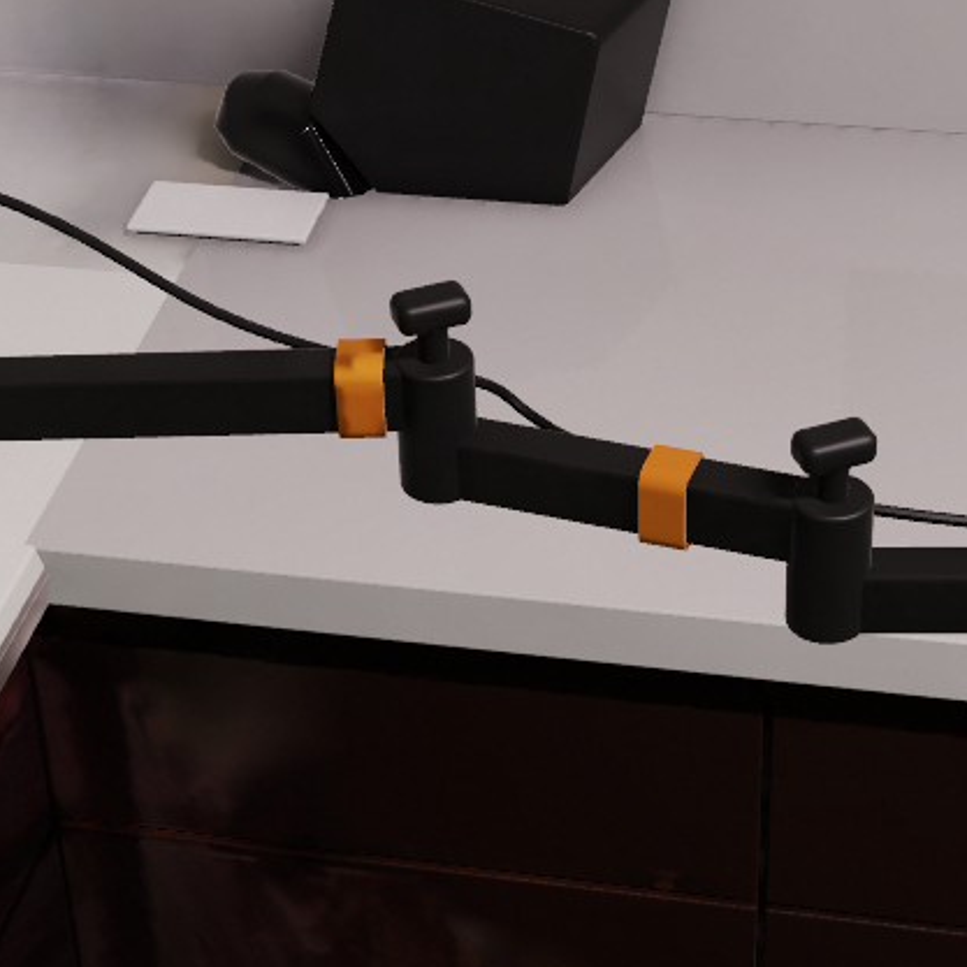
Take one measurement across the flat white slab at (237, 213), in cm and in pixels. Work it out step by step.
Actual size ~ 11.6 cm
Edges: (139, 206), (317, 219)
Size in the image = sqrt((317 - 139)**2 + (219 - 206)**2) = 178 px
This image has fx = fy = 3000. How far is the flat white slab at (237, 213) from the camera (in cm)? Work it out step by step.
Depth = focal length * actual size / size in the image = 3000 * 11.6 / 178 = 195.5 cm
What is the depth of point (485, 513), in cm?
162.6
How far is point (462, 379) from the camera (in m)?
1.01
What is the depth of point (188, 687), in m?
1.69
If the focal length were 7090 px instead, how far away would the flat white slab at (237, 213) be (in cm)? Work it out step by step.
Depth = focal length * actual size / size in the image = 7090 * 11.6 / 178 = 462.0 cm
